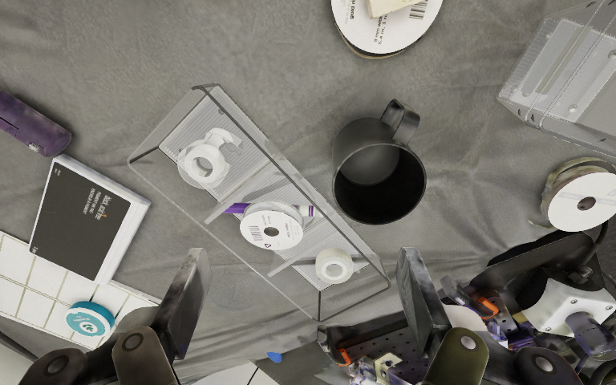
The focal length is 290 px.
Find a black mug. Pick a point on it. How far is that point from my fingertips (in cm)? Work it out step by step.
Where the fingertips would meet: pixel (303, 244), depth: about 14.2 cm
Black mug: pixel (387, 167), depth: about 32.1 cm
Ahead = object depth - fingertip depth = 32.1 - 14.2 = 17.9 cm
Right of the fingertips: about 9.1 cm
Down from the fingertips: about -5.4 cm
Straight-line distance = sqrt(ahead^2 + right^2 + down^2) = sqrt(17.9^2 + 9.1^2 + (-5.4)^2) = 20.8 cm
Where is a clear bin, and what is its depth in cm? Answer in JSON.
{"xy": [561, 34], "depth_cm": 23.5}
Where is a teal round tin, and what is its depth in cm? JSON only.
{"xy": [97, 317], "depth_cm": 49.3}
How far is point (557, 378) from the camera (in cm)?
7.7
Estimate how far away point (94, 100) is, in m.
0.337
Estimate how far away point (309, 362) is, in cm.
56.5
